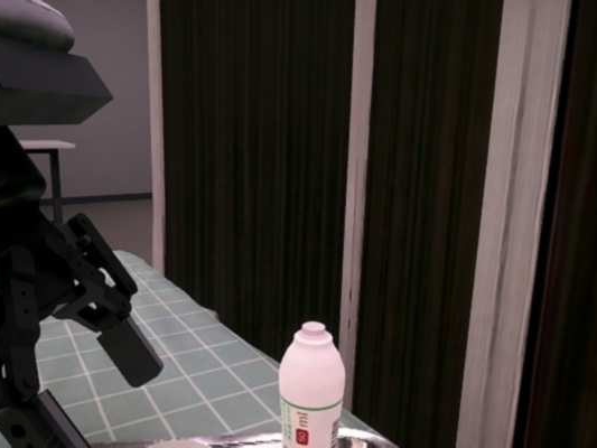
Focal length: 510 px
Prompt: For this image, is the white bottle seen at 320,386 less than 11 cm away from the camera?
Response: No.

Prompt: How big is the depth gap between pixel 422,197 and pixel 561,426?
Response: 18.2 cm.

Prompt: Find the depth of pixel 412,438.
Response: 68.7 cm.

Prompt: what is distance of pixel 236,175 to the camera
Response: 107.2 cm.

